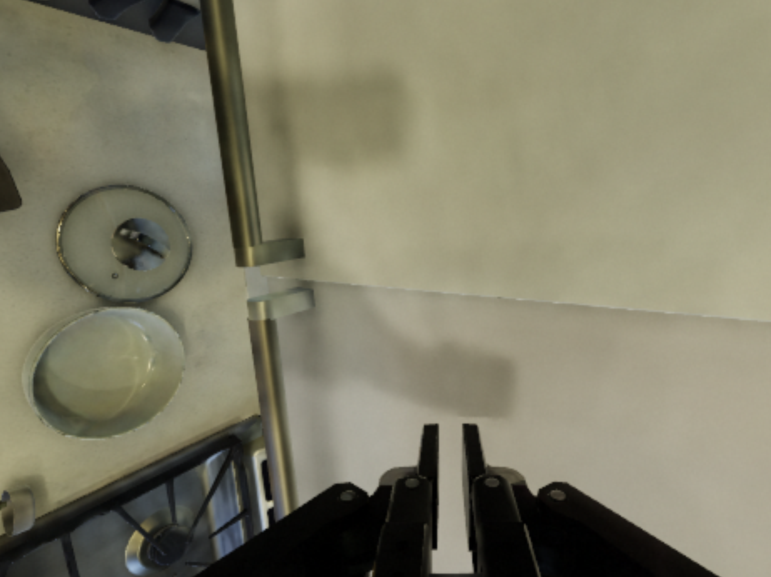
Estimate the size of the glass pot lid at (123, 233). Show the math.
Real span: about 16.9 cm
Edges: (123, 185), (123, 301)
Apparent span = 301 - 185 = 116 px
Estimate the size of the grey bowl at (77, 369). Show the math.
Real span: about 17.9 cm
Edges: (103, 308), (103, 440)
Apparent span = 440 - 308 = 132 px
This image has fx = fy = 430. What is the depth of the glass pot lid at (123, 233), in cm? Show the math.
Depth = focal length * real span / apparent span = 430 * 16.9 / 116 = 62.6 cm
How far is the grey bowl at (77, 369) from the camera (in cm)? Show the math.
Depth = focal length * real span / apparent span = 430 * 17.9 / 132 = 58.3 cm
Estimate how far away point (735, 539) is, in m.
0.154
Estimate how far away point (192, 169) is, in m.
0.711
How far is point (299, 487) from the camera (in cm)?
30.0
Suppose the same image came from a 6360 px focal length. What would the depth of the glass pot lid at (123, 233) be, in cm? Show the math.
Depth = focal length * real span / apparent span = 6360 * 16.9 / 116 = 926.6 cm
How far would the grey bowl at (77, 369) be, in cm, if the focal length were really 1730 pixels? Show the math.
Depth = focal length * real span / apparent span = 1730 * 17.9 / 132 = 234.6 cm
